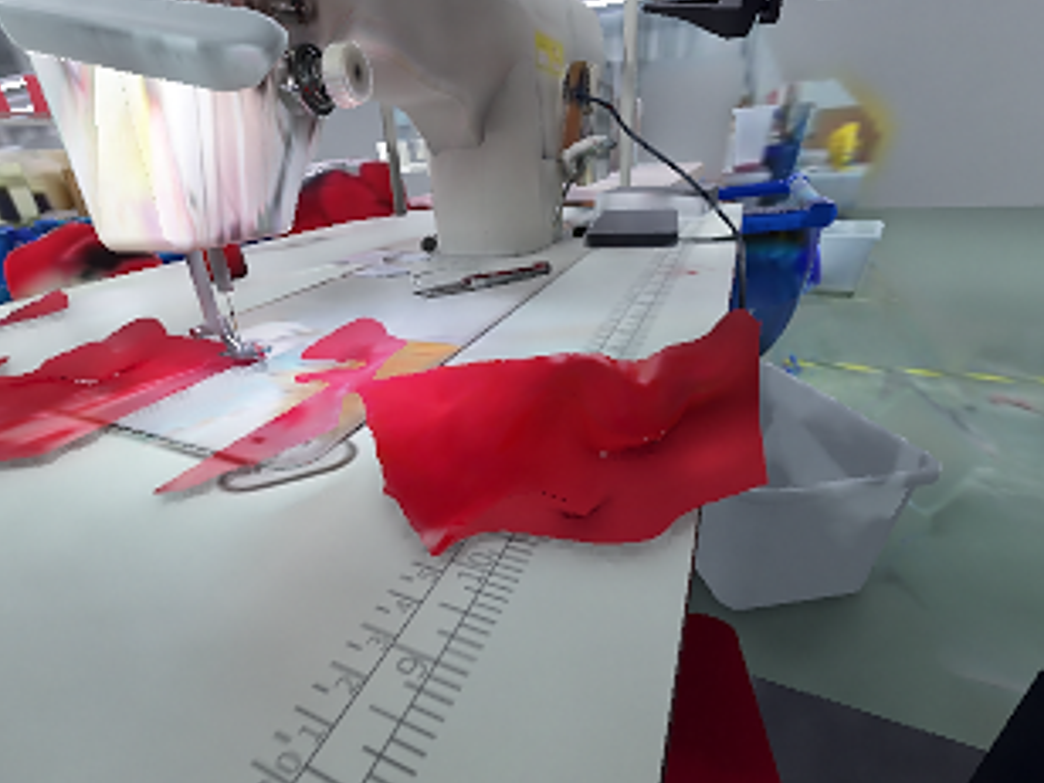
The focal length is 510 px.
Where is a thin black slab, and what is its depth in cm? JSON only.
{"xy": [645, 232], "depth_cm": 44.6}
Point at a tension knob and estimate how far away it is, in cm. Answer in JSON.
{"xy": [337, 76], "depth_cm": 19.4}
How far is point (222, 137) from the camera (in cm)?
19.6
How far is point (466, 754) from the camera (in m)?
0.084
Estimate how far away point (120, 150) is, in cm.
19.0
